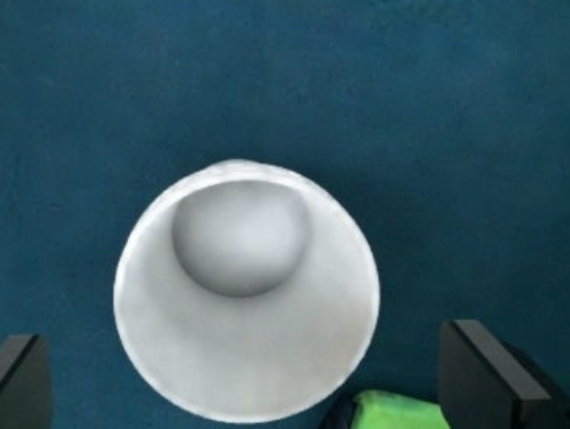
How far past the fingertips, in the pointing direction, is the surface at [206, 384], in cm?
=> 4.5 cm.
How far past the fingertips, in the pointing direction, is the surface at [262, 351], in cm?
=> 6.6 cm.
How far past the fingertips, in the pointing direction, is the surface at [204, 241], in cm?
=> 10.8 cm.
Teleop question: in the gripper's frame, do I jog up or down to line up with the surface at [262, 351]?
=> Down.
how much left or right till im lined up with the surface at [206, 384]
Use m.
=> Left 0.011 m.
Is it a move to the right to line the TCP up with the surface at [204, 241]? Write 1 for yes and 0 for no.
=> 0
